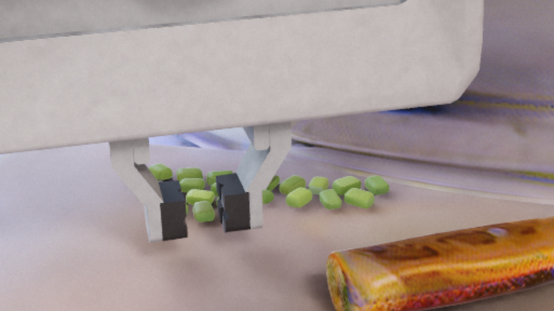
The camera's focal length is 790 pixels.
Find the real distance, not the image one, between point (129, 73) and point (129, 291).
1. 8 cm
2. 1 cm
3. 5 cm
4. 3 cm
1. 8 cm
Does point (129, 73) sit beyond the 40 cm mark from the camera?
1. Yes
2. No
2. No
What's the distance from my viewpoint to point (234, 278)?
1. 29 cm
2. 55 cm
1. 29 cm
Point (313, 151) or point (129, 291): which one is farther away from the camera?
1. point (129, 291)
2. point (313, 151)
2. point (313, 151)
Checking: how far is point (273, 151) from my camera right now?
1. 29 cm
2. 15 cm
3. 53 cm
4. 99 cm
1. 29 cm
